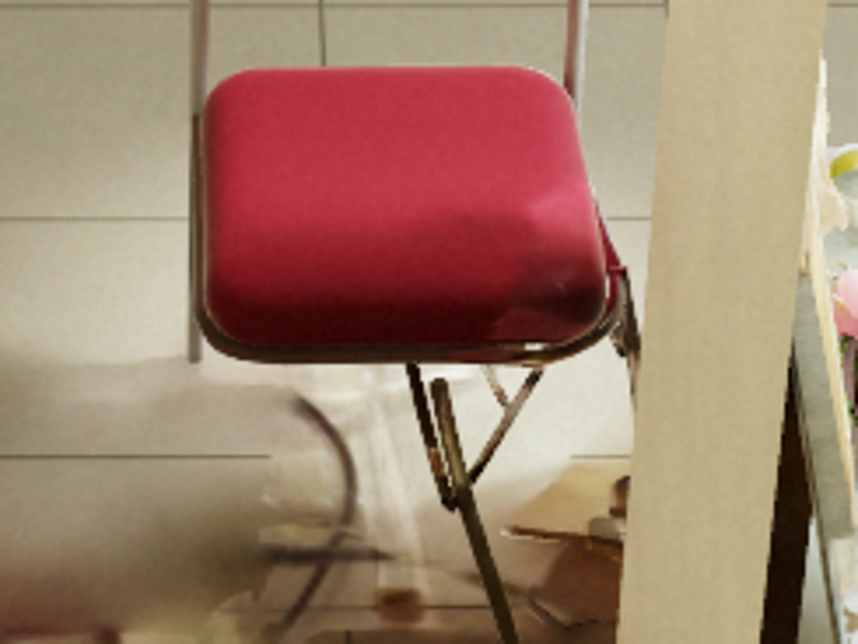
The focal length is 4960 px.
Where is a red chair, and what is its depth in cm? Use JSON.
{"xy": [502, 204], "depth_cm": 472.7}
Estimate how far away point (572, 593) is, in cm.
496.6
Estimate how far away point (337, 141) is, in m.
4.805
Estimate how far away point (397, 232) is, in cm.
468.9
